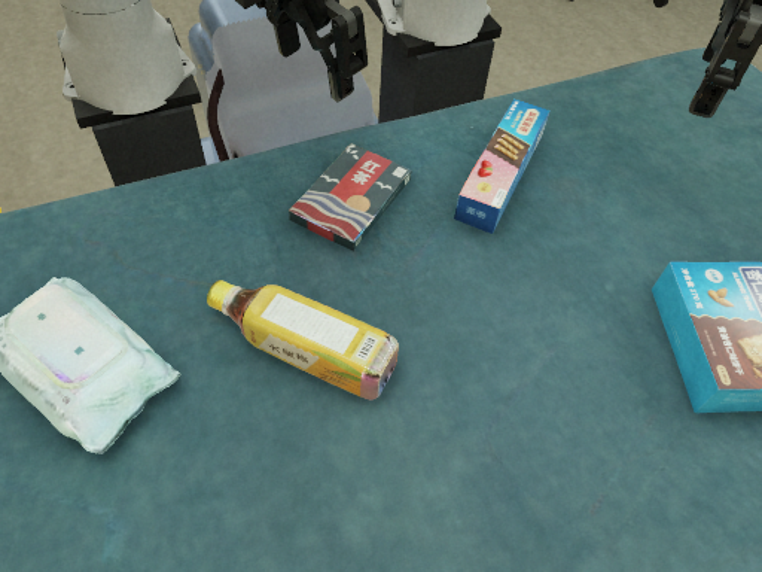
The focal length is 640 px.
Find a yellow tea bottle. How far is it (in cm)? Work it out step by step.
Pixel: (274, 307)
Endpoints: (224, 297), (391, 372)
Size in the image = √((391 − 224)² + (372 − 297)²) = 183 px
Real size ≈ 19.3 cm
Distance from the camera = focal length × real size / size in the image = 640 × 19.3 / 183 = 67.5 cm
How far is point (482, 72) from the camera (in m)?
1.09
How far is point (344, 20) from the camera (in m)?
0.51
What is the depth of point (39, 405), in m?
0.59
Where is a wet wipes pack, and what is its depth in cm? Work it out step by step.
Pixel: (78, 355)
Endpoints: (19, 305), (135, 416)
Size in the image = √((135 − 19)² + (416 − 305)²) = 161 px
Real size ≈ 15.9 cm
Distance from the camera = focal length × real size / size in the image = 640 × 15.9 / 161 = 63.2 cm
